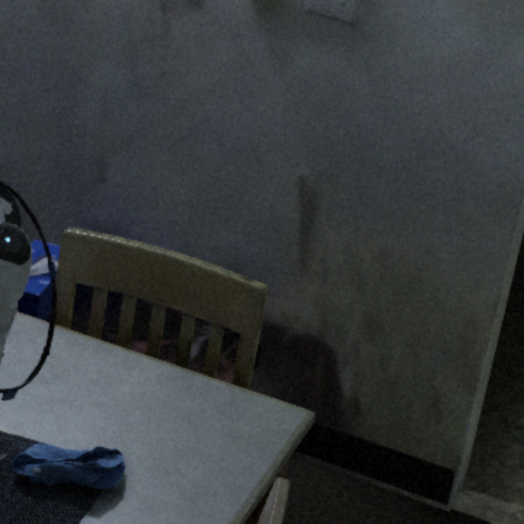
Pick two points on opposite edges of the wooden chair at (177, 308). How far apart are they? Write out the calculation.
True span ≈ 41.1 cm
Edges: (56, 268), (258, 336)
Span in pixels = √((258 − 56)² + (336 − 268)²) = 213 px
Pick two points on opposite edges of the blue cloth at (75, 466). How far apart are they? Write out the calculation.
True span ≈ 17.8 cm
Edges: (13, 463), (124, 469)
Span in pixels = √((124 − 13)² + (469 − 463)²) = 111 px
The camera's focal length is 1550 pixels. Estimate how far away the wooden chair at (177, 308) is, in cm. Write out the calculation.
Depth = focal length × true span ÷ span in pixels = 1550 × 41.1 ÷ 213 = 299.1 cm
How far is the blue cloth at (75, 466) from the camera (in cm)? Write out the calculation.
Depth = focal length × true span ÷ span in pixels = 1550 × 17.8 ÷ 111 = 248.6 cm
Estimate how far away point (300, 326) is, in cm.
373.1
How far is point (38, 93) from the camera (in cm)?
370.9
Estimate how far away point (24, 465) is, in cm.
250.0
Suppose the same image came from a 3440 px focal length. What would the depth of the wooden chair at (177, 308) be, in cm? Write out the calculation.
Depth = focal length × true span ÷ span in pixels = 3440 × 41.1 ÷ 213 = 663.8 cm
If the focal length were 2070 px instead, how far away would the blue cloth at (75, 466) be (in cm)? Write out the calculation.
Depth = focal length × true span ÷ span in pixels = 2070 × 17.8 ÷ 111 = 331.9 cm
